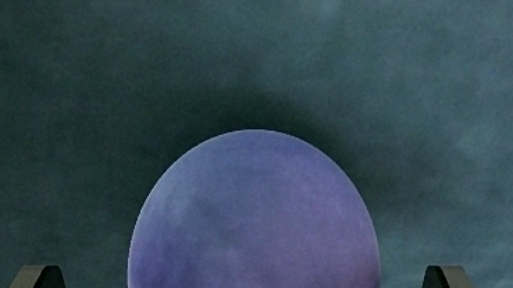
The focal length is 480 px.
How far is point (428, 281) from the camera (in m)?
0.111
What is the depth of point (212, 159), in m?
0.099
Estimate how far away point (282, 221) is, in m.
0.089
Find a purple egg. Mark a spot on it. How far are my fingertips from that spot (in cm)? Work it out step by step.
Where the fingertips would meet: at (244, 273), depth ≈ 12.1 cm
Purple egg: at (230, 276), depth ≈ 8.7 cm
Forward = object depth − fingertip depth = 8.7 − 12.1 = -3.4 cm
Right of the fingertips ≈ -0.1 cm
Down from the fingertips ≈ -0.9 cm
Distance = √(forward² + right² + down²) = √((-3.4)² + (-0.1)² + (-0.9)²) = 3.5 cm
